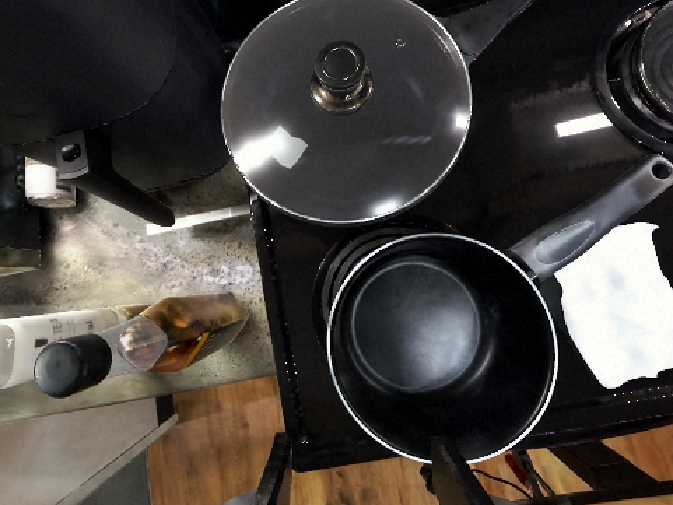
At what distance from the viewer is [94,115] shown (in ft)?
0.788

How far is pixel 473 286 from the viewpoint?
0.289 m

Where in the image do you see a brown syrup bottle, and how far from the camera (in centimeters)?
[186,333], 24.3 centimeters

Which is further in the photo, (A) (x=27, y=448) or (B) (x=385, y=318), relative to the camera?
(A) (x=27, y=448)

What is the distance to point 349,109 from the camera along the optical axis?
9.30 inches

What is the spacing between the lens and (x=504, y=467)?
108.8cm

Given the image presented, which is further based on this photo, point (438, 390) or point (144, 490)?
point (144, 490)

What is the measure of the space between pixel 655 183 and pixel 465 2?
0.326 m

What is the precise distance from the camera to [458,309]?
29.1cm

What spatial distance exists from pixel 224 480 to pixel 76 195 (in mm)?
1408

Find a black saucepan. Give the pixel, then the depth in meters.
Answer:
(469, 321), 0.289 meters

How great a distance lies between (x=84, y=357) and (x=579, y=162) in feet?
1.742

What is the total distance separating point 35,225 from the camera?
0.391 metres

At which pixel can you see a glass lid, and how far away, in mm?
[353,79], 215 mm

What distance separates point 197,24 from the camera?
0.996 ft

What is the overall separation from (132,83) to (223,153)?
0.138 m

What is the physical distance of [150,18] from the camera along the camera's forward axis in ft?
0.734

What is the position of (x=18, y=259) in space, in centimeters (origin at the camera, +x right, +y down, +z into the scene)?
(-46.6, 1.1, 36.4)

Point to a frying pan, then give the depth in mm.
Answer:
(509, 4), 257 mm

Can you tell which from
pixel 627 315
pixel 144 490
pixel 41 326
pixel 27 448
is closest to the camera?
pixel 41 326

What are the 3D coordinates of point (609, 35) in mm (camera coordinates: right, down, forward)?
(354, -281, 320)

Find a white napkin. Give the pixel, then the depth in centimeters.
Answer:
(623, 308), 28.8 centimeters
